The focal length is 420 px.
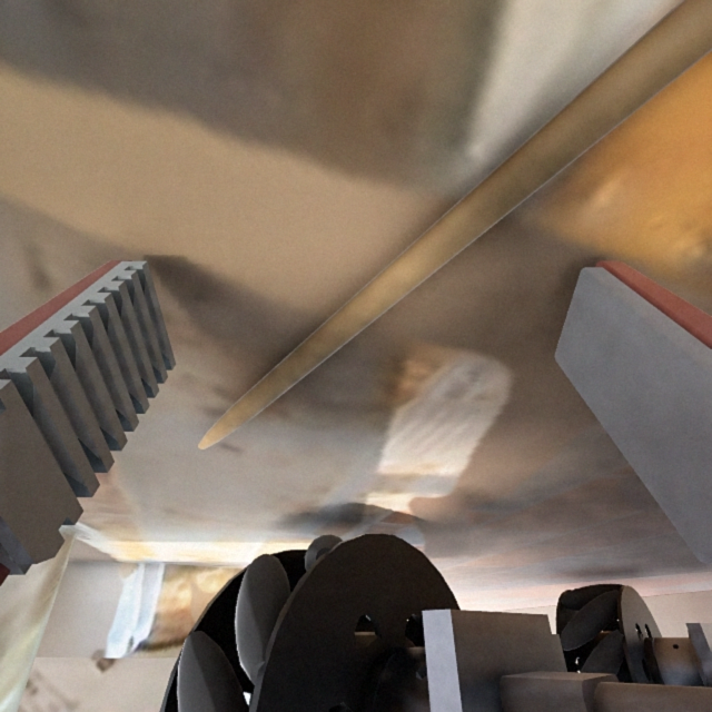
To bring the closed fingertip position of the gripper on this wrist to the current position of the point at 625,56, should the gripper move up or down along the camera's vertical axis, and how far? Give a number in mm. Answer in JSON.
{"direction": "up", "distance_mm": 27}

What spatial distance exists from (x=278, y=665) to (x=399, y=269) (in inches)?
5.74

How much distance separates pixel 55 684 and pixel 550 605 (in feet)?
3.185

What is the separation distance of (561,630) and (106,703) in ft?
1.424

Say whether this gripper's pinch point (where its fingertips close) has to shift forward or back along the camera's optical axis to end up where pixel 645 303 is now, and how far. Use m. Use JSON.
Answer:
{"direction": "back", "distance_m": 0.017}

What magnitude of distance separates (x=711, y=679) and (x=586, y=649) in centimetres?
10.5

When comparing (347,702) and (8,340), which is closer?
(8,340)

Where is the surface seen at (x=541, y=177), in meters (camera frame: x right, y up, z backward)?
(0.025, 0.024, -0.057)

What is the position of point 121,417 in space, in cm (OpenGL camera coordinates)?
(-3.4, -0.9, -6.2)

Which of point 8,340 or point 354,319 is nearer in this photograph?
point 8,340

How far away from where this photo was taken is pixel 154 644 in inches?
13.47

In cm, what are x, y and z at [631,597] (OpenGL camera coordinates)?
(29.1, -25.6, -44.6)

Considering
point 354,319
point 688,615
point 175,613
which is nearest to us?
point 354,319

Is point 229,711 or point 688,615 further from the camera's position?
point 688,615

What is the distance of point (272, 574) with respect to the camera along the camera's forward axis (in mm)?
189

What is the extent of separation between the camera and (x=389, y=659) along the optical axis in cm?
17.2

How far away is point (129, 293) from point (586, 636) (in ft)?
1.711

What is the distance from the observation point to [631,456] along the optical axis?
0.057 m

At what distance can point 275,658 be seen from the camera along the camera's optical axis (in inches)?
5.74

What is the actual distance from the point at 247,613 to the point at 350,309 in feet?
0.469

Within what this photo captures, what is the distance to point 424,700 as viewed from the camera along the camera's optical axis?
146 mm

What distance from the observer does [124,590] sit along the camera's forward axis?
1.165 feet

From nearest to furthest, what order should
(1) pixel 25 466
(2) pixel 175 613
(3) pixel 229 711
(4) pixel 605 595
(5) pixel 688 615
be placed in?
(1) pixel 25 466 → (3) pixel 229 711 → (2) pixel 175 613 → (4) pixel 605 595 → (5) pixel 688 615

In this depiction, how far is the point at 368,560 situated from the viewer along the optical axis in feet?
0.641

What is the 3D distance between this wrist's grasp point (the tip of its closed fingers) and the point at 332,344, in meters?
0.017

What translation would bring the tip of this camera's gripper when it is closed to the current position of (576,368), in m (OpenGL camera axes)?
(0.035, -0.009, 0.003)

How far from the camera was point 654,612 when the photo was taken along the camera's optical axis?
0.744 meters
